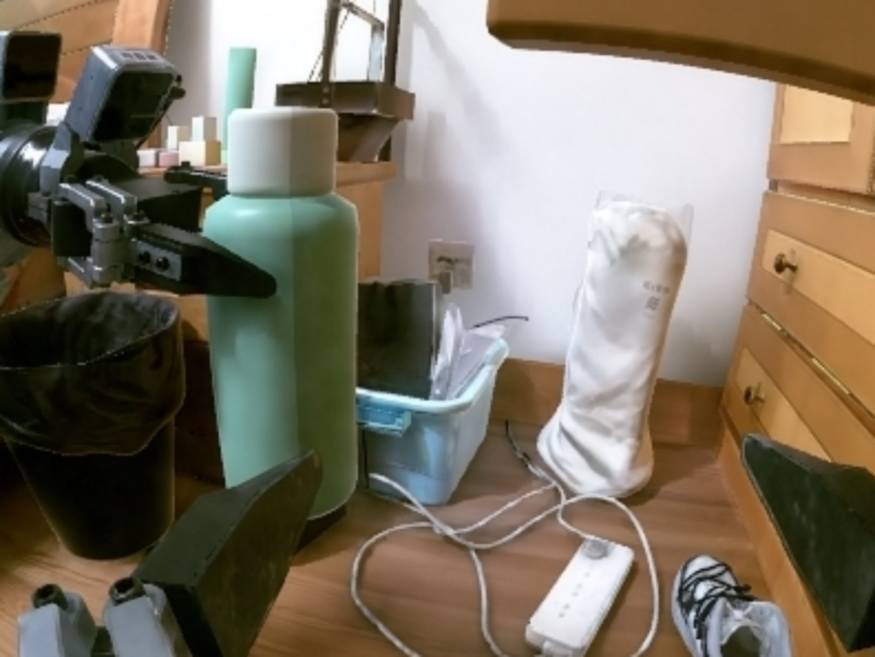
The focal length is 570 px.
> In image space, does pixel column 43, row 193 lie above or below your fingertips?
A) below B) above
B)
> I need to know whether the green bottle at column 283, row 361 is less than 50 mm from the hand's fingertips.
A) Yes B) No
B)
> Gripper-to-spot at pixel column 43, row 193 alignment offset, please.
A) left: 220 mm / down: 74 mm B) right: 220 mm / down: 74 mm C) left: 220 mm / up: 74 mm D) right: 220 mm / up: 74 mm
C)
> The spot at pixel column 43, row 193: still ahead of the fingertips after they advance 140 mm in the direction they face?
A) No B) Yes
A)
